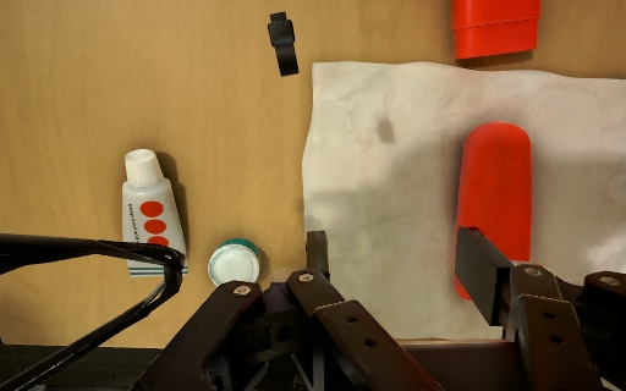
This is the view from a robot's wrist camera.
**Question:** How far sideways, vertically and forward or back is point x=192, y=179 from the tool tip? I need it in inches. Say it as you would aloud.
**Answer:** left four inches, up zero inches, forward three inches

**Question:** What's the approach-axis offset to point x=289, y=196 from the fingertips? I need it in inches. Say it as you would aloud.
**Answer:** three inches

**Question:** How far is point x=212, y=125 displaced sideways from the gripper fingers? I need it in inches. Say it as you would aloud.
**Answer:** left three inches

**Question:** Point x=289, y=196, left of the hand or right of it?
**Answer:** left

